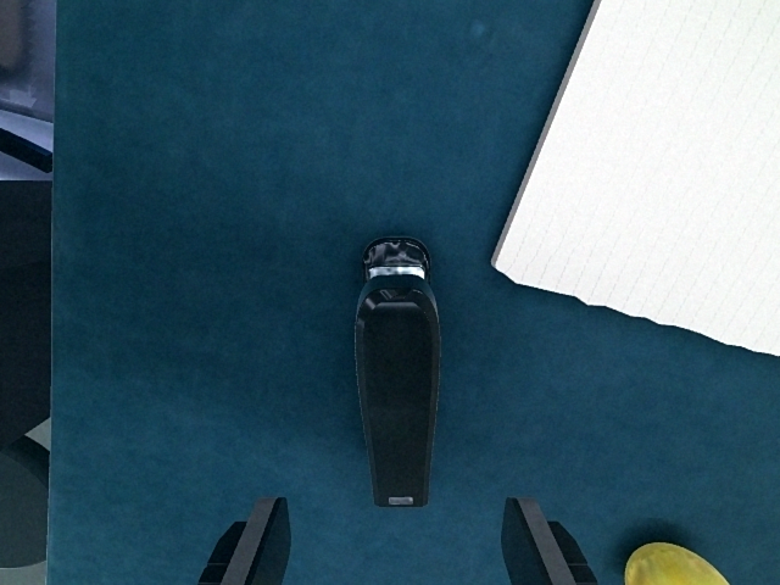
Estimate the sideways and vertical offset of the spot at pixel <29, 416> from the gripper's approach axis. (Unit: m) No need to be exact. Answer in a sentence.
It's 0.27 m left and 0.07 m down in the gripper's frame.
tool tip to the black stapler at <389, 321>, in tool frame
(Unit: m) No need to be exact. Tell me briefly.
0.00 m left, 0.05 m up and 0.03 m forward.
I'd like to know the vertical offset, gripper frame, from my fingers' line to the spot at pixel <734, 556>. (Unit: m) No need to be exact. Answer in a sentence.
It's 0.13 m down.
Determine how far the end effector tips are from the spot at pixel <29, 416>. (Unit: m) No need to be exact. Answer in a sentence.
The spot at pixel <29, 416> is 0.31 m away.
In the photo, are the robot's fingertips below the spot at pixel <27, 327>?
Yes.
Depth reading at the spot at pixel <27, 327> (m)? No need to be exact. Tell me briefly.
About 0.22 m from the camera.
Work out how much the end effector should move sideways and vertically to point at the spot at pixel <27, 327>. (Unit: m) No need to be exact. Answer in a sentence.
You'd go 0.24 m left and 0.00 m up.
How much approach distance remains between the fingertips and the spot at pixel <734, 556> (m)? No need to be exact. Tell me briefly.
0.08 m in the pointing direction.
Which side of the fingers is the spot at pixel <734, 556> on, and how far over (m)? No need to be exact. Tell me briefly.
Just about 0.21 m right.
